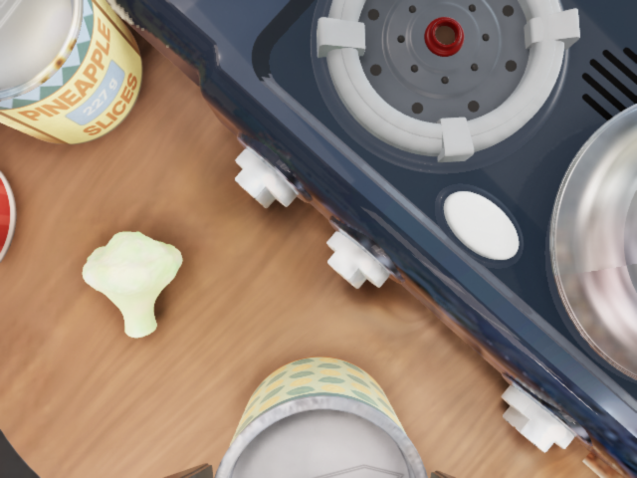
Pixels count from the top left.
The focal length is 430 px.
What left-right and up-down translation of the end effector aligns it with the stove knob at [347, 259], leaving depth alone? Use a full sentence.
=> The in-plane displacement between the gripper axis and the stove knob at [347, 259] amounts to 0.9 cm to the right and 6.6 cm up.
From fingertips to the white stove button, what's the distance? Use a full sentence.
=> Measured at the fingertips, my distance to the white stove button is 10.0 cm.
From fingertips to the green broccoli, what's the distance? Use a full sentence.
=> From the end effector fingertips to the green broccoli it is 10.0 cm.
gripper has to go right for the surface at [601, 257]? (Y/N)
=> Y
How far does the camera sit from the stove knob at [347, 259]? Use a full sentence.
=> From the viewpoint of this photo, the stove knob at [347, 259] is 15.8 cm away.
How far is the surface at [520, 467] from my fingertips? Use a full sentence.
=> The separation between the fingertips and the surface at [520, 467] measures 9.4 cm.
How far forward must the end effector still travel before its fingertips come level with the surface at [241, 252]? Use a full sentence.
=> The fingertips would come level with the surface at [241, 252] after a forward move of 6.3 cm.
Is the surface at [241, 252] right of the gripper or left of it? Use a full sentence.
=> To grasp the surface at [241, 252], the jaws have to slide left.
